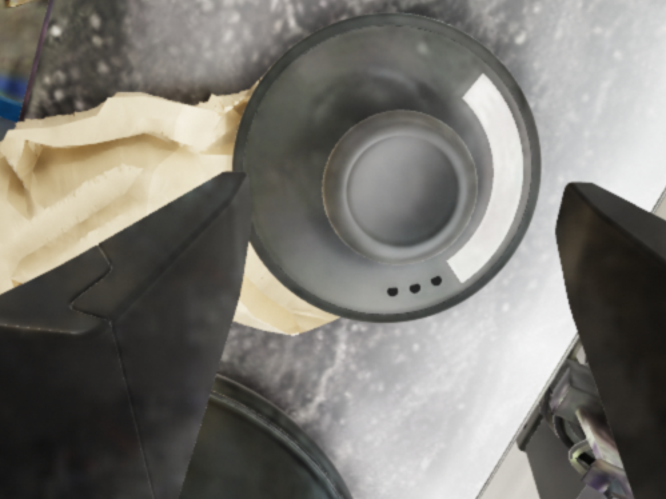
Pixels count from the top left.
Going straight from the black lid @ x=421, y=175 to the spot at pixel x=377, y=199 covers 1 cm.
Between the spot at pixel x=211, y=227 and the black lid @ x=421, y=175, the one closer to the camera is the spot at pixel x=211, y=227.
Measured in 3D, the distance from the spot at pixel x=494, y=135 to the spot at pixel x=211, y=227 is 10 cm.
